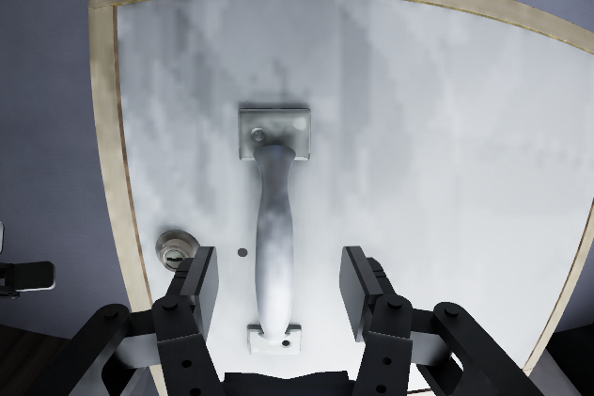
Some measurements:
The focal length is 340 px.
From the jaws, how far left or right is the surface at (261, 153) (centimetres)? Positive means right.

-0.7

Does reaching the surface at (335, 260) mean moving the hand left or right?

right

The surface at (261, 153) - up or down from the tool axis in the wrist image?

up

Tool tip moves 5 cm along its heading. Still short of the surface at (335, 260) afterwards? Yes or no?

no

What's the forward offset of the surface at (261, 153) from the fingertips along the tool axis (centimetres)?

1.4

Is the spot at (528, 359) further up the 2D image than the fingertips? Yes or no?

no

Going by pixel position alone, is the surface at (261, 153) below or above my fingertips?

above

